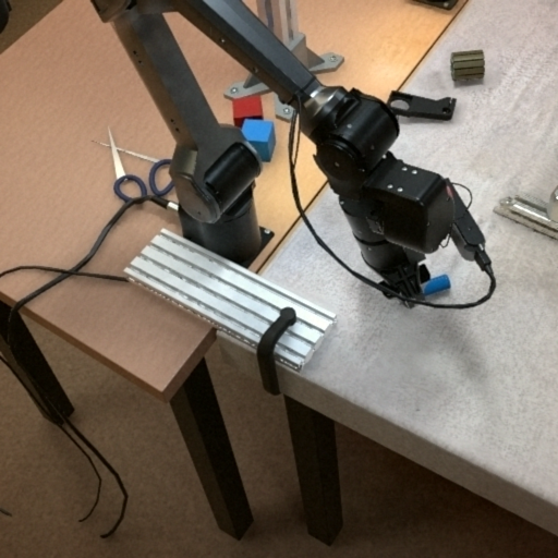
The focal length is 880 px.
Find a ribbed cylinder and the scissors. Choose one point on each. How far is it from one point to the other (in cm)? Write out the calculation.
Ribbed cylinder: pixel (475, 70), depth ≈ 122.7 cm
Scissors: pixel (116, 186), depth ≈ 119.1 cm
Gap across the image ≈ 52.4 cm
Depth gap = 122.7 − 119.1 = 3.6 cm
Distance = √(gap across the image² + depth gap²) = √(52.4² + 3.6²) = 52.5 cm
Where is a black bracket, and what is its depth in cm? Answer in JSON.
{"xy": [433, 111], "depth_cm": 120.1}
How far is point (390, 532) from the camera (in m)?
1.629
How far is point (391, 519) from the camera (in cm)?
164.4
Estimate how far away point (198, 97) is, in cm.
95.1
